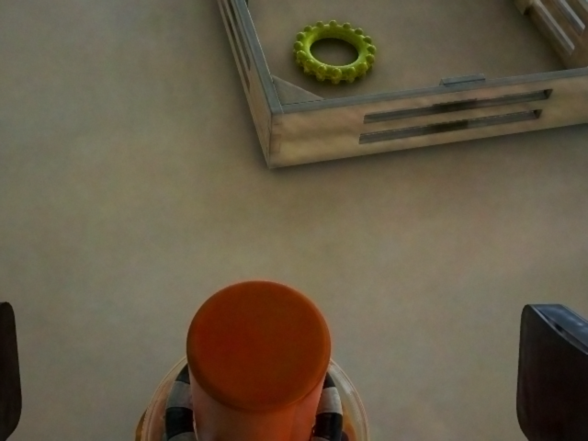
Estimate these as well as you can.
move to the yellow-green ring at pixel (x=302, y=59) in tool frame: Right by 11 mm, up by 84 mm, forward by 417 mm.
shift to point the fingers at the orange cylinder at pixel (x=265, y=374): Left by 3 mm, down by 27 mm.
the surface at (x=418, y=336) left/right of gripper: Right.
